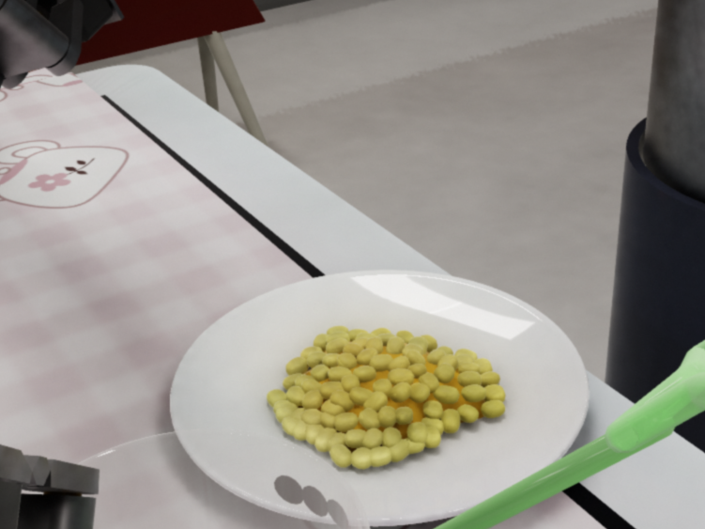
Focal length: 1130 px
Measured in 3D, the distance from pixel (334,347) to pixel (338,370) is 21 mm.
The camera's distance to pixel (338,370) comes out to 424 mm.
Pixel (487,234) appears at a camera distance of 2154 mm.
Pixel (528,246) sits 2108 mm from the camera.
